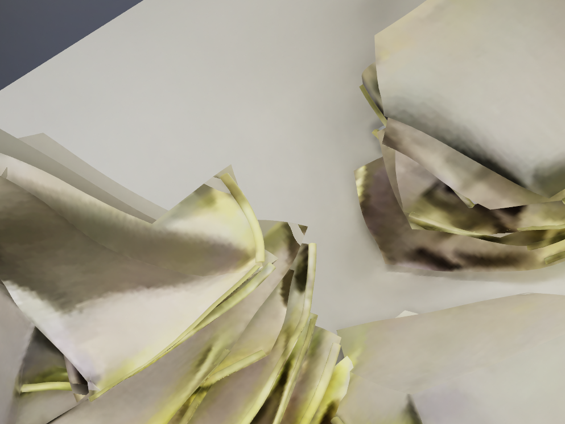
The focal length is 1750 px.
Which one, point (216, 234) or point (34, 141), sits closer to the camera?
point (216, 234)

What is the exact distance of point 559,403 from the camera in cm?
162.9

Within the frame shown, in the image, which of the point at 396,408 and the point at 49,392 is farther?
the point at 396,408

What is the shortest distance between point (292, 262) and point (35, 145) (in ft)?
0.899

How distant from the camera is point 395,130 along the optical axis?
72.91 inches

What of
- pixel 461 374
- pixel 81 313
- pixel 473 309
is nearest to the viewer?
pixel 81 313

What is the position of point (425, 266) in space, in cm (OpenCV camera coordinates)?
(15.0, 5.7, 183.9)

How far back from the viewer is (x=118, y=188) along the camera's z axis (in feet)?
5.318

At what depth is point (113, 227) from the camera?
151.4 centimetres

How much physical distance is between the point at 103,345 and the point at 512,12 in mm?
672

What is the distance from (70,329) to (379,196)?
0.554m

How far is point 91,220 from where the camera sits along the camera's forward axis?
1.522 meters

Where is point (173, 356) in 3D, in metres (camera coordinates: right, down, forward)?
(-0.095, 0.127, 1.535)

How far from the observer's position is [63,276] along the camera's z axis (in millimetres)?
1482

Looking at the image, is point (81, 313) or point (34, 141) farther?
point (34, 141)

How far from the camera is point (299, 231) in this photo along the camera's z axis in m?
1.629

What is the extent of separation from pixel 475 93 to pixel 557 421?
0.372 metres

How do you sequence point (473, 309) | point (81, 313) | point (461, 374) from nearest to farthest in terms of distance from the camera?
point (81, 313) → point (461, 374) → point (473, 309)

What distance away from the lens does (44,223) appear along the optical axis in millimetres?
1522

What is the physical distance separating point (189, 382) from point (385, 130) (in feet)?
1.467

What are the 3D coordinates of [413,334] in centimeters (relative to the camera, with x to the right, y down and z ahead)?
(13.2, 12.3, 175.9)

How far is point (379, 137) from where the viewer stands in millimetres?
1914

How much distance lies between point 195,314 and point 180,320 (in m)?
0.014
